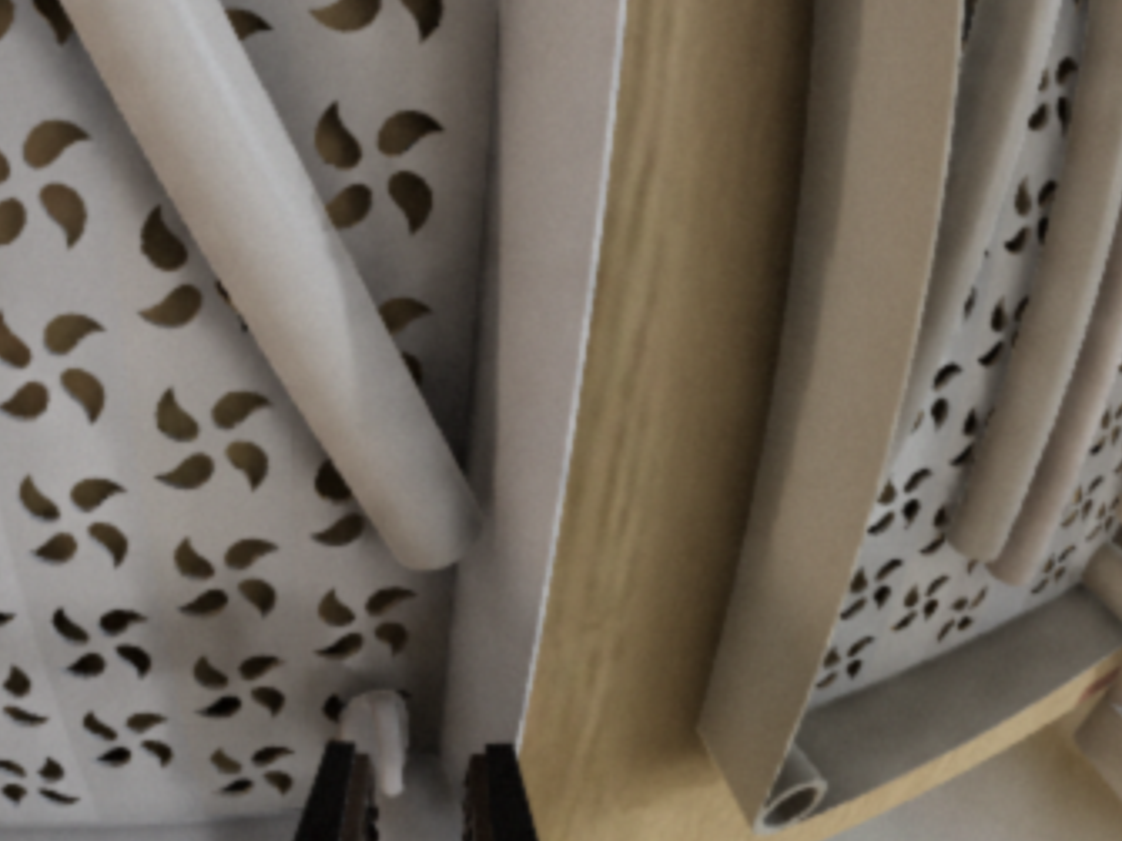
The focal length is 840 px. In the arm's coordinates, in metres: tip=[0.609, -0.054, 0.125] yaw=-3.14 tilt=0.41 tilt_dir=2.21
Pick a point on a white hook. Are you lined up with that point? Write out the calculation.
White hook: pixel (360, 718)
Spot straight below the gripper: (359, 602)
Error right in the picture ≈ -0.003 m
Error up in the picture ≈ -0.026 m
Picture right, in the arm's axes = (cos(yaw), sin(yaw)) = (cos(-3.14), sin(-3.14)) = (-1.000, -0.002)
Picture up, in the arm's axes = (-sin(yaw), cos(yaw)) = (0.002, -1.000)
Move = error right × picture right + error up × picture up = -0.003 × (-1.000, -0.002) + (-0.026) × (0.002, -1.000) = (0.003, 0.026) m
New position = tip + move = (0.609, -0.054) + (0.003, 0.026) = (0.612, -0.028) m
Distance to move = √(0.003² + 0.026²) = 0.026 m
Lined up (within 0.02 m)? 0.026 ≥ 0.02, so no
